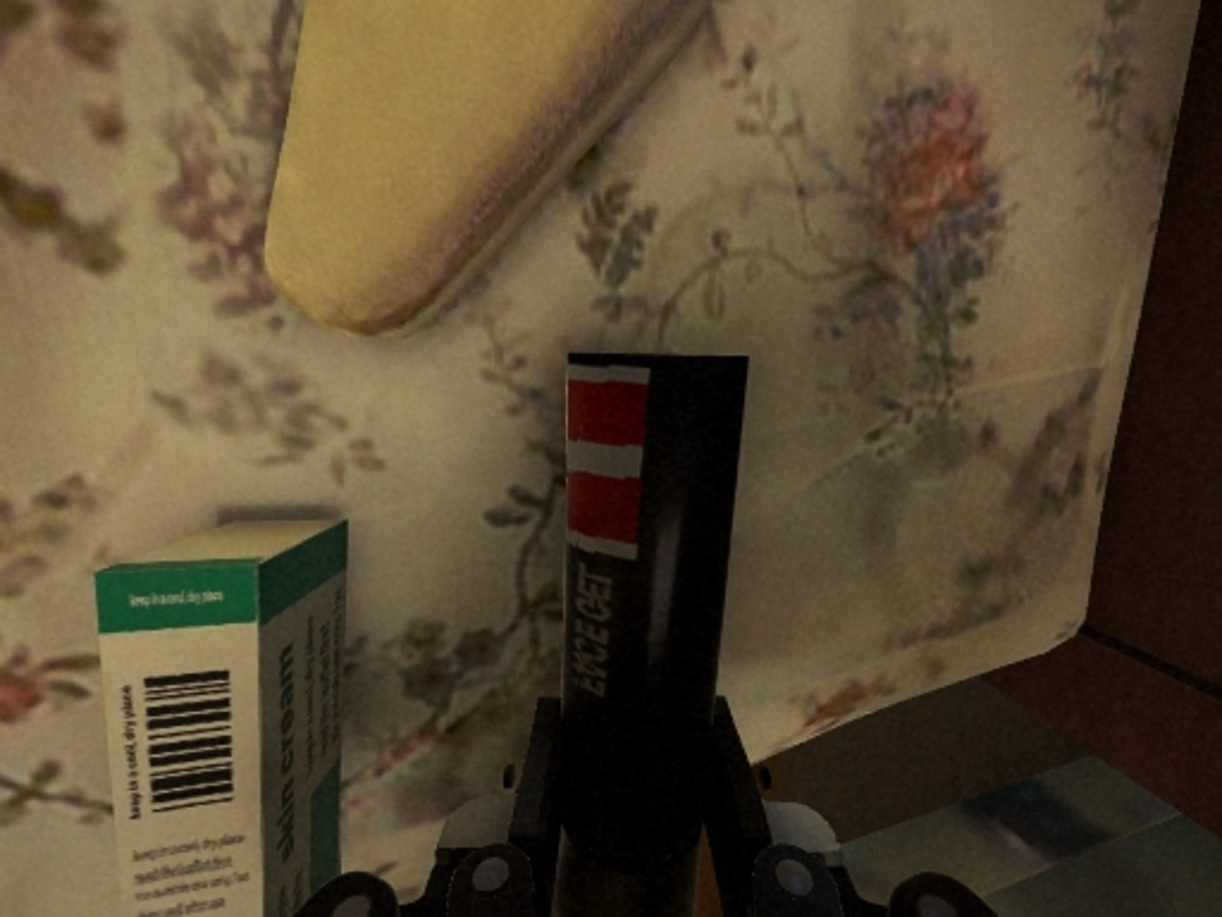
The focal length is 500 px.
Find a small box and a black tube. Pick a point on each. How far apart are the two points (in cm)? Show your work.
Small box: pixel (182, 688), depth ~ 9.2 cm
Black tube: pixel (662, 602), depth ~ 9.6 cm
Difference in the image plane ~ 9.0 cm
Depth difference = 9.6 - 9.2 = 0.4 cm
Distance = sqrt(difference in the image plane**2 + depth difference**2) = sqrt(9.0**2 + 0.4**2) = 9.0 cm
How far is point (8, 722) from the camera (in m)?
0.114
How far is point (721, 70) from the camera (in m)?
0.120
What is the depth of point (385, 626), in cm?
13.0
